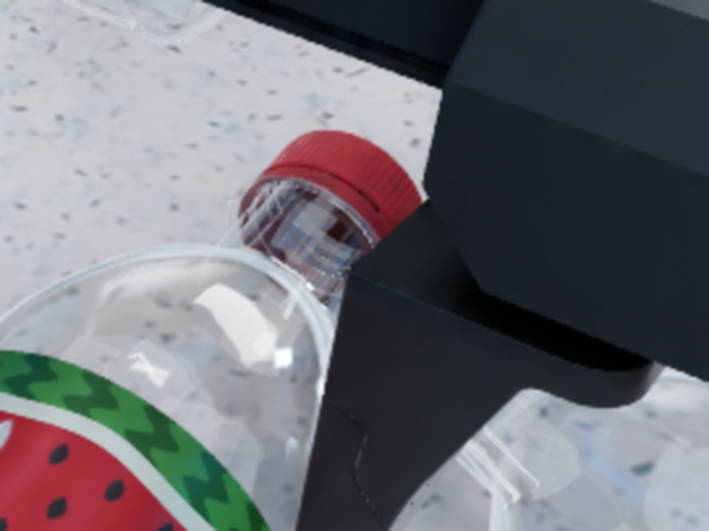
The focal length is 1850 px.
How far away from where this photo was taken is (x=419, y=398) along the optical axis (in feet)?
0.591

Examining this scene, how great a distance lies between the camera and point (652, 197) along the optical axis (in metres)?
0.155

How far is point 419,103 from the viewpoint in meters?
0.390

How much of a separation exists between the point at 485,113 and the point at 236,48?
0.811 ft

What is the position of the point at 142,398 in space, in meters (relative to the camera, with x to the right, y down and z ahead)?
(-0.028, 0.018, 0.247)

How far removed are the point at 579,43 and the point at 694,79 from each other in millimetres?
10

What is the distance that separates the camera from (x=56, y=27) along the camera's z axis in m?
0.403

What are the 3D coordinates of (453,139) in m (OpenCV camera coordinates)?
(0.009, -0.011, 0.161)

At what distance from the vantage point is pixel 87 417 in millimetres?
243

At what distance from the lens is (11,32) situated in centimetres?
40.1

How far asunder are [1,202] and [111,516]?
141mm

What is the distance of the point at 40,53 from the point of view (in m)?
0.396

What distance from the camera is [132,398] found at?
246mm

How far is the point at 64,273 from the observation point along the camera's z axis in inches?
13.77

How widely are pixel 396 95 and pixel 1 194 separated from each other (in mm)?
86

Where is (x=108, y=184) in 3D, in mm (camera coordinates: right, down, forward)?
(-49, -16, 368)
